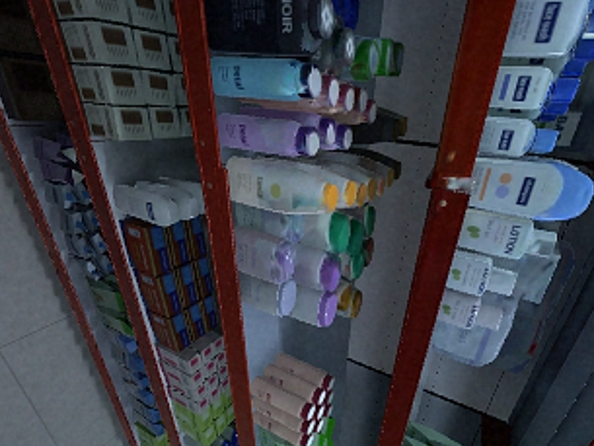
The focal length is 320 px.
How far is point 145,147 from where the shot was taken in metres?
0.775

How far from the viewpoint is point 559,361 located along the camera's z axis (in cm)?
70.0

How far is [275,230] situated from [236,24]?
0.258m

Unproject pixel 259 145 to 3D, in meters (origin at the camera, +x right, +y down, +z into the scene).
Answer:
(-0.043, -0.093, 0.461)

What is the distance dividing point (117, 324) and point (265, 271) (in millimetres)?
676

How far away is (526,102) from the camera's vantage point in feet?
1.189

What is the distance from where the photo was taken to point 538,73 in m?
0.352

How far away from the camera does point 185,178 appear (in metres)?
0.871

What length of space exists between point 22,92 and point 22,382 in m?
0.827

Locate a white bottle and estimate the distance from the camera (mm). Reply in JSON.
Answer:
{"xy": [546, 26], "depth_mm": 341}

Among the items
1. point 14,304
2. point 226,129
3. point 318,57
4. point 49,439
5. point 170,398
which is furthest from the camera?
point 49,439

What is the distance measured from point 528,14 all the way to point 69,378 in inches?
58.48

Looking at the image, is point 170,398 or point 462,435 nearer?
point 170,398

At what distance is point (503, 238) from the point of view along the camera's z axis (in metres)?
0.400

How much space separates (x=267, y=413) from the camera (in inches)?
26.56

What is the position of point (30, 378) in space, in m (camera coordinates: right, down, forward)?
(-0.814, 0.503, 1.032)

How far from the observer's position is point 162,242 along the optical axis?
73.7cm

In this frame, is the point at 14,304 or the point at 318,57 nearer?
the point at 318,57

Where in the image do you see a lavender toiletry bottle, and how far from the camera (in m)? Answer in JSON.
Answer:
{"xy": [261, 263], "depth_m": 0.515}
